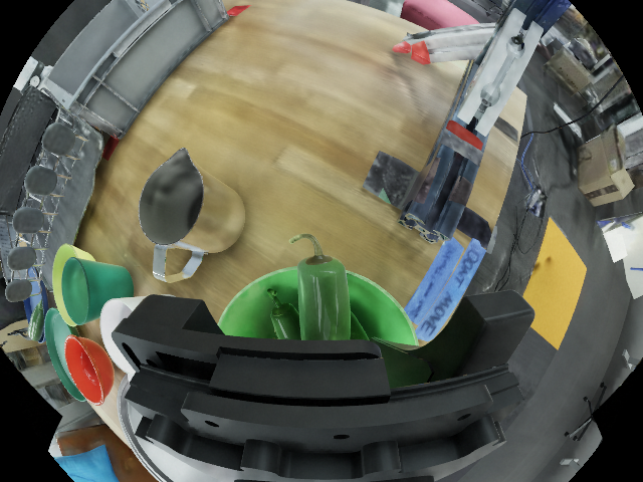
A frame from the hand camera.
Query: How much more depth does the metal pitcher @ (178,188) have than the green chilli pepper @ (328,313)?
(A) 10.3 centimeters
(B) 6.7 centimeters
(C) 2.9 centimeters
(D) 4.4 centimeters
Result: B
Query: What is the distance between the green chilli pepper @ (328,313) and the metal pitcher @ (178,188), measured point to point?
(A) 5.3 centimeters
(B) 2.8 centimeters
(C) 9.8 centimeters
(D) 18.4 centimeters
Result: D
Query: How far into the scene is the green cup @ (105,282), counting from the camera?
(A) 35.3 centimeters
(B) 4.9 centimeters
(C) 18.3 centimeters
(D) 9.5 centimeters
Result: C
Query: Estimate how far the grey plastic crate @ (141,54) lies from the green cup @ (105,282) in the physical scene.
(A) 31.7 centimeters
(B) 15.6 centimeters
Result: A
